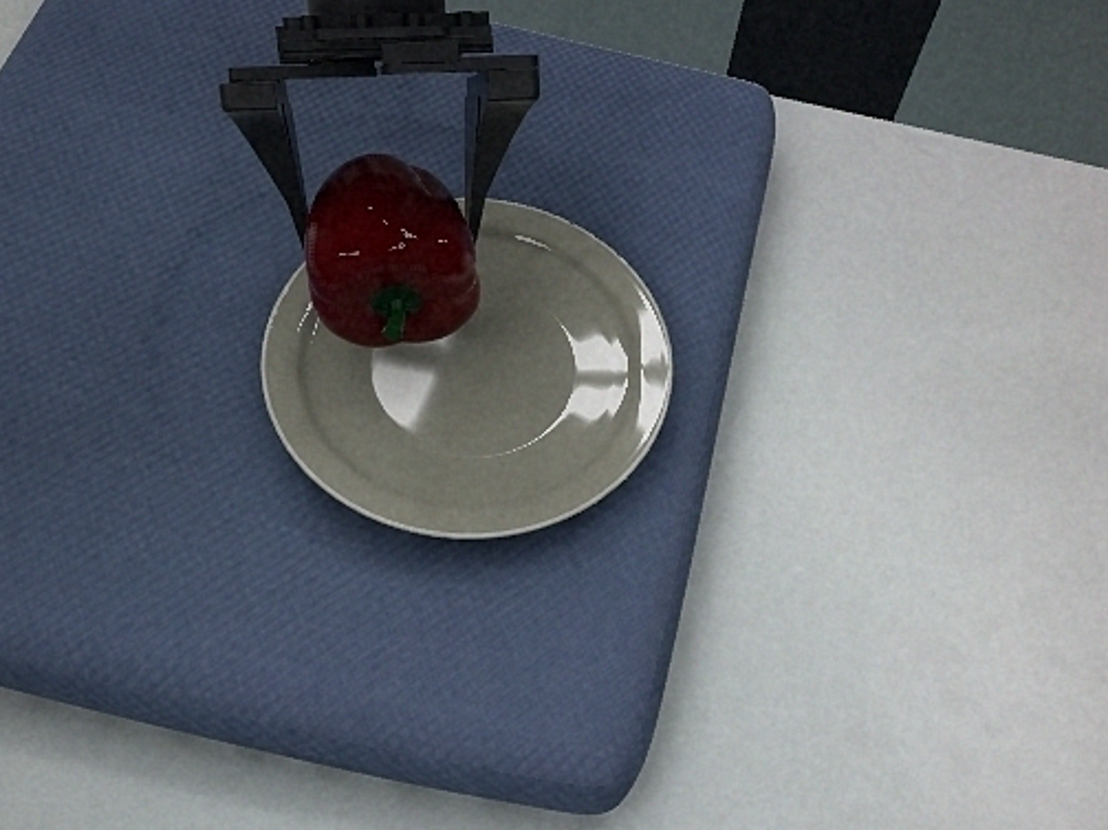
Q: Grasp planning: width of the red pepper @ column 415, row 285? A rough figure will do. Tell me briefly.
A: Just about 3 inches.
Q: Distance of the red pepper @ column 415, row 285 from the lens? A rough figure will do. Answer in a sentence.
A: It's 22 inches away.
